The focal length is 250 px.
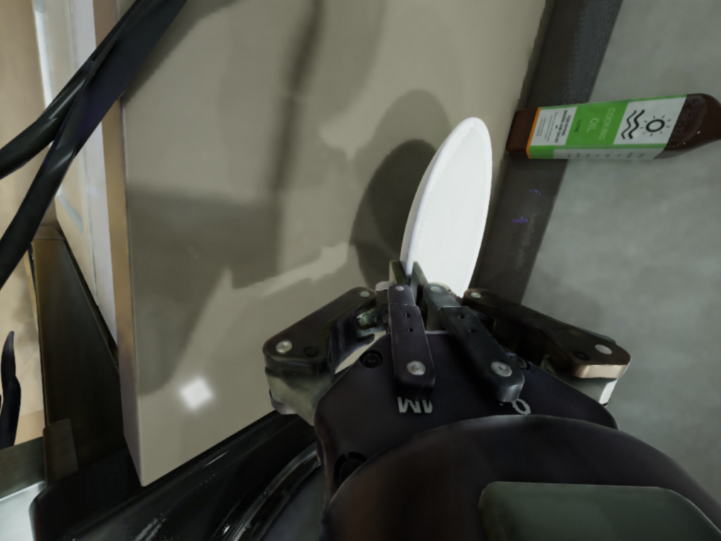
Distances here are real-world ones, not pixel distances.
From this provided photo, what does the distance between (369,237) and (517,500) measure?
19.5 centimetres

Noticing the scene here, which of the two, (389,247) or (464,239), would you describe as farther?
(464,239)

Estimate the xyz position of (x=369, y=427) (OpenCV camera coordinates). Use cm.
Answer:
(0.2, 4.0, 6.4)

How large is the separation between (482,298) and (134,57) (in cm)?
15.2

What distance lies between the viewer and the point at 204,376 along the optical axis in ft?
0.43

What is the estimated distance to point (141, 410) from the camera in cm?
11.3

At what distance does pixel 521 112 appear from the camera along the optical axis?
454mm

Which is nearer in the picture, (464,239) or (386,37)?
(386,37)

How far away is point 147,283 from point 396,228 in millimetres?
195

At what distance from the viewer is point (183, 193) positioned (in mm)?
103

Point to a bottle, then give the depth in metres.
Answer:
(612,125), 0.385 metres

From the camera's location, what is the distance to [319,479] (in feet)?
0.72

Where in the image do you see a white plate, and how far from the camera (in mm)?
[466, 184], 254 mm

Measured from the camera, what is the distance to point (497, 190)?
52.7 cm

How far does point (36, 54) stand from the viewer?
0.57 meters

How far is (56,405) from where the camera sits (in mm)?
173

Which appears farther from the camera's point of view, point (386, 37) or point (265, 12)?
point (386, 37)

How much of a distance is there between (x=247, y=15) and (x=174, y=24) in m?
0.03

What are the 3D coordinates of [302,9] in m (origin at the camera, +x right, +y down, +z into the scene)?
(-0.028, -0.127, 0.120)
